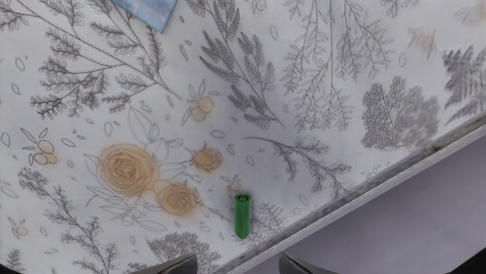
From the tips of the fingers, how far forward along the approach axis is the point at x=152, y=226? 1.3 in
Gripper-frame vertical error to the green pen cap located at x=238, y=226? Down by 0.5 in
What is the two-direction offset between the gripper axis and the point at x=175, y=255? Left by 2.1 in, down by 1.8 in
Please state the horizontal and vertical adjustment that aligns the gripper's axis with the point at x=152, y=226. Left by 2.7 in, down by 0.6 in
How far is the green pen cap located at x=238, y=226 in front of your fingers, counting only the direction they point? 1.1 in
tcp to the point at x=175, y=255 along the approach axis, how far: 1.4 in
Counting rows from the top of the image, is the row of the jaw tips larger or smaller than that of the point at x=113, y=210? Larger
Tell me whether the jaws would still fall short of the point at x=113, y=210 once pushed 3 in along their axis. Nope
